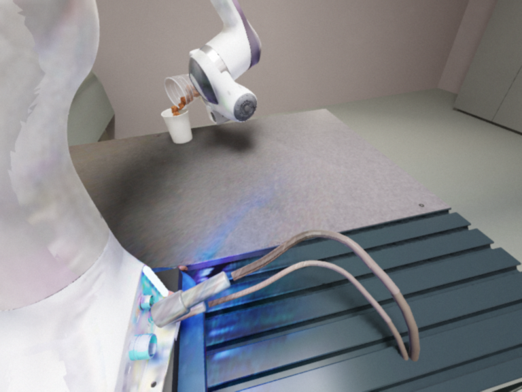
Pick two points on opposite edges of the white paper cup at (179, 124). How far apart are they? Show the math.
True span: about 7.0 cm
Edge pixels: (167, 127), (190, 123)
Span in the image = sqrt((190 - 167)^2 + (127 - 123)^2) = 23 px
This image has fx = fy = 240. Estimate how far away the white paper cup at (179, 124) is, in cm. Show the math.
Depth = focal length * true span / span in the image = 240 * 7.0 / 23 = 73.0 cm
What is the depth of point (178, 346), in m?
0.305
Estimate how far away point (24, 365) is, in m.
0.201
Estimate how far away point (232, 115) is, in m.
0.582
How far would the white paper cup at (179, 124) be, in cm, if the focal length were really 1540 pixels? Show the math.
Depth = focal length * true span / span in the image = 1540 * 7.0 / 23 = 468.7 cm
